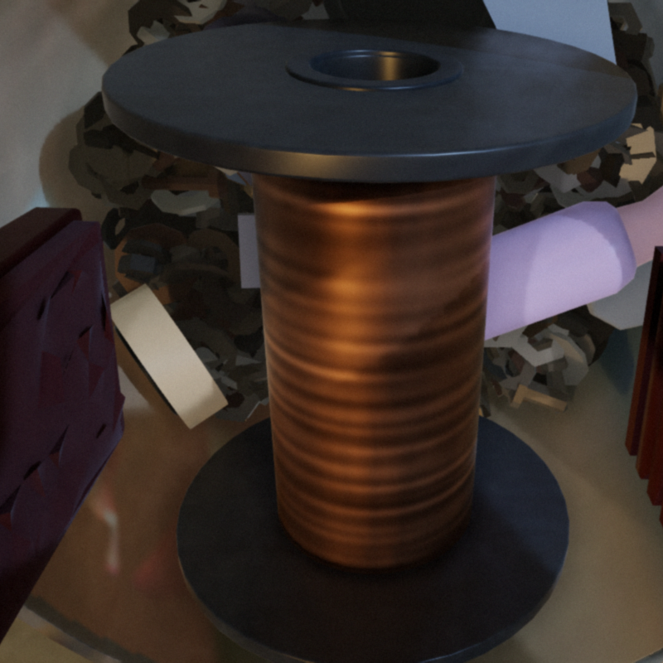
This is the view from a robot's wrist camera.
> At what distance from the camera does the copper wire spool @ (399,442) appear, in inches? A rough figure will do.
4
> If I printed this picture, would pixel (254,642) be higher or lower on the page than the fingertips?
Lower.
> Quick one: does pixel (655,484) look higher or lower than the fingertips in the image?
Lower.
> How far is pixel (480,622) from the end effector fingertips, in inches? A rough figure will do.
2
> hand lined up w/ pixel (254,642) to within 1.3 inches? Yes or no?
No.
